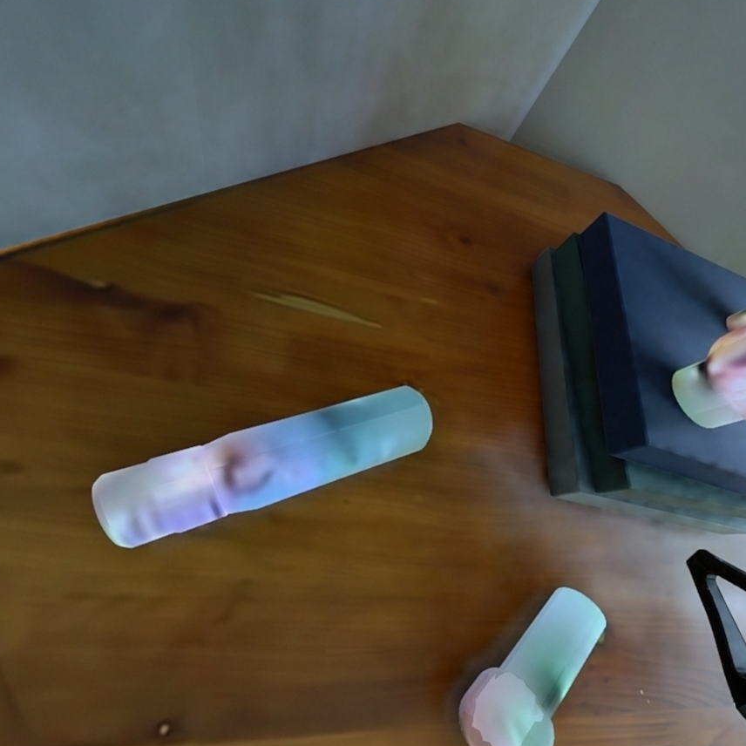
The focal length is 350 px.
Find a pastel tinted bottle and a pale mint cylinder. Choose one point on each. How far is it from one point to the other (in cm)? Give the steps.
Pastel tinted bottle: pixel (153, 504), depth ≈ 14.4 cm
Pale mint cylinder: pixel (505, 715), depth ≈ 16.2 cm
Offset across the image ≈ 18.4 cm
Depth offset = 16.2 − 14.4 = 1.8 cm
Distance = √(offset across the image² + depth offset²) = √(18.4² + 1.8²) = 18.5 cm
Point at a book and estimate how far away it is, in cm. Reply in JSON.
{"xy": [562, 471], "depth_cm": 24.8}
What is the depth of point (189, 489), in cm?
14.9
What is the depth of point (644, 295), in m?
0.25
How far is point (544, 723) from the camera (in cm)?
16.4
